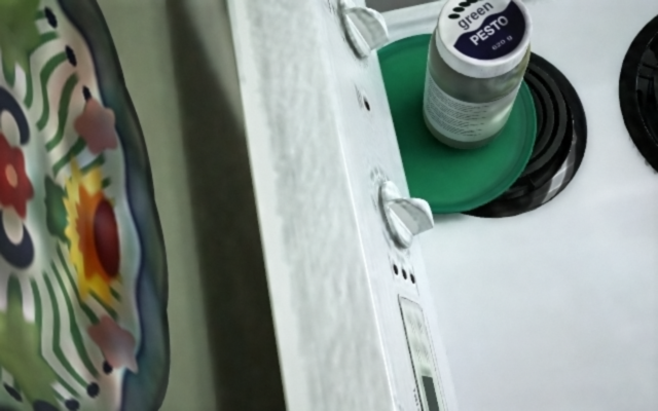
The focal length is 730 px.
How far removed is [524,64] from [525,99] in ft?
0.45

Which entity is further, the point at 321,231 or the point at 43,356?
the point at 321,231

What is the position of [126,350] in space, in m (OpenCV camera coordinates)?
(-0.077, 0.056, 0.279)

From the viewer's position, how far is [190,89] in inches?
25.17

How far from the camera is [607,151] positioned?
717mm

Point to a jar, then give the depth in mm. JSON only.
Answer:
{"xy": [468, 115], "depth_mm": 634}

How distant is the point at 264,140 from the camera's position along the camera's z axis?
1.584 feet

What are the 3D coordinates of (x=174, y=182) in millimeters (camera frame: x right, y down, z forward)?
(-105, -16, 496)

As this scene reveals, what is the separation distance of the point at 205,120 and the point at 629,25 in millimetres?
449

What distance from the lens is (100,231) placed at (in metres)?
0.30

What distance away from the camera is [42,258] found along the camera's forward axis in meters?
0.24

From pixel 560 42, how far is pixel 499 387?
361 mm

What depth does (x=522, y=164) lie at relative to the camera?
0.70 meters

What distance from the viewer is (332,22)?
1.755 feet

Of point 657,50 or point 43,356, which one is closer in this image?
point 43,356

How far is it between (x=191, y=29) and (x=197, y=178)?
8.03 inches

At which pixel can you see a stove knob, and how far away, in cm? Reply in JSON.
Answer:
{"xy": [366, 38], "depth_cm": 57.7}

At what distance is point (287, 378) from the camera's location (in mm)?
428

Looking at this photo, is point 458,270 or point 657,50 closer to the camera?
point 458,270
